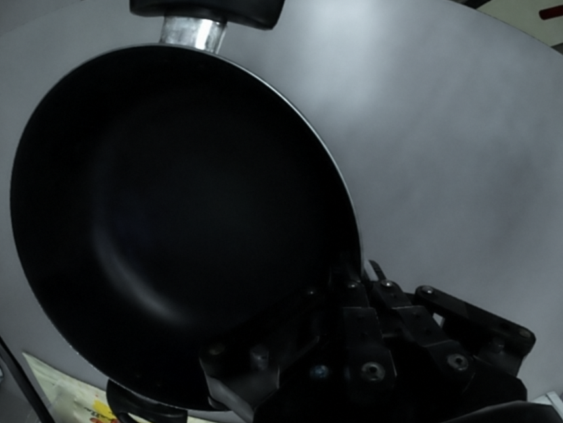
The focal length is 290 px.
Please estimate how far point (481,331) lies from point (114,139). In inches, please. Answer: About 11.2in.
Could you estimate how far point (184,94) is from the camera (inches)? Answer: About 8.2in.
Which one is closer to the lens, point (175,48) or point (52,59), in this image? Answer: Point (175,48).
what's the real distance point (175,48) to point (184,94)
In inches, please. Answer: About 4.0in.
